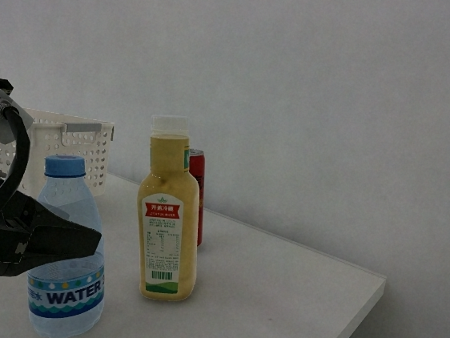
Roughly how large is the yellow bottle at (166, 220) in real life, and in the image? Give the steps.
True span ~ 18.7 cm
Edge pixels: (163, 300), (171, 130)
Apparent span = sqrt((171 - 163)**2 + (300 - 130)**2) = 170 px
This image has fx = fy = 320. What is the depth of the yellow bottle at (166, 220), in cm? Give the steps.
Distance = focal length * true span / apparent span = 320 * 18.7 / 170 = 35.2 cm
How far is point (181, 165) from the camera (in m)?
0.336
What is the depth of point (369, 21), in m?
0.402
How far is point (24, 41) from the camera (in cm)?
117.1
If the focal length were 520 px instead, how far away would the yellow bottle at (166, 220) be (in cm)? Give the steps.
Distance = focal length * true span / apparent span = 520 * 18.7 / 170 = 57.2 cm
